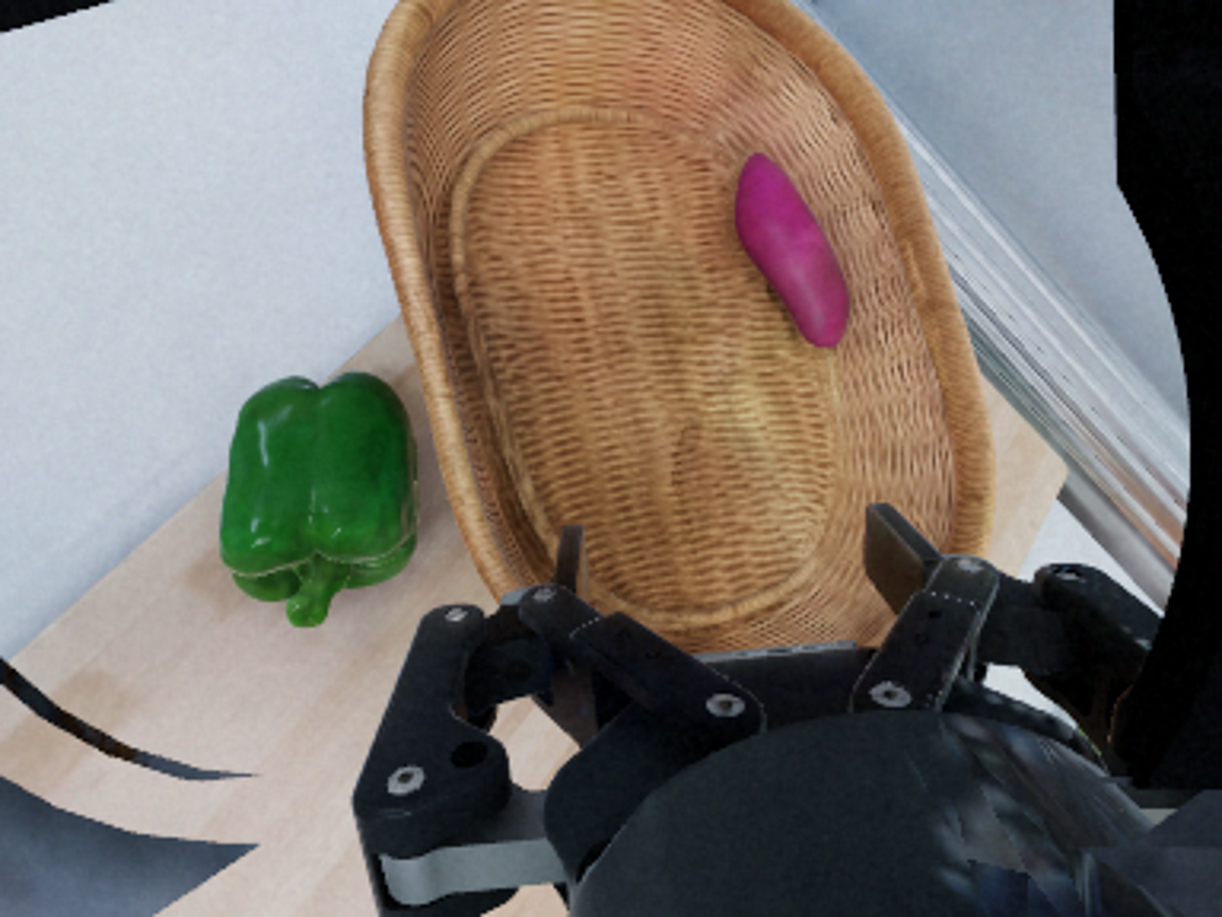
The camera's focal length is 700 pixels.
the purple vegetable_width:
3.9 centimeters
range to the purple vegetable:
36.4 centimeters
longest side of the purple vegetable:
10.3 centimeters
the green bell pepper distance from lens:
24.1 centimeters
